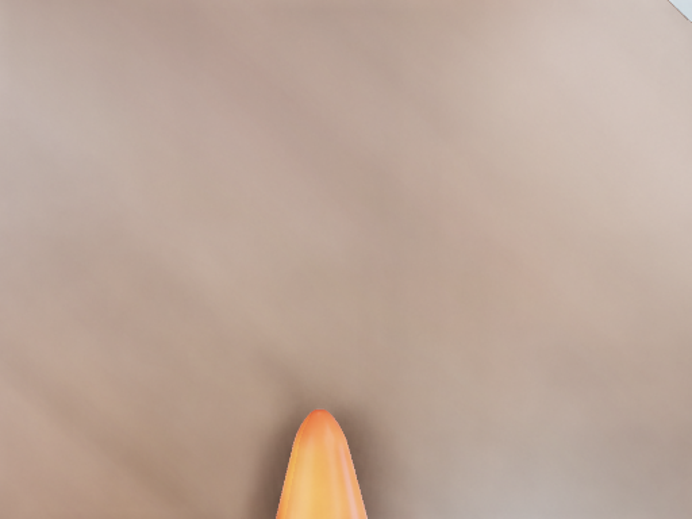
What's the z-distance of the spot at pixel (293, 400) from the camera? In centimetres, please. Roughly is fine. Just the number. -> 17
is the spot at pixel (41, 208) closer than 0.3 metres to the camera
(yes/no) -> yes
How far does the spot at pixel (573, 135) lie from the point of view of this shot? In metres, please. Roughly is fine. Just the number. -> 0.17
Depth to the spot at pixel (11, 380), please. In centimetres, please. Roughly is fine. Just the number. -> 16
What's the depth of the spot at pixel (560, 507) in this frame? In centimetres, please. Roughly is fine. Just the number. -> 17
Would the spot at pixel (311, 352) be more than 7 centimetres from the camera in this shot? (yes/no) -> yes
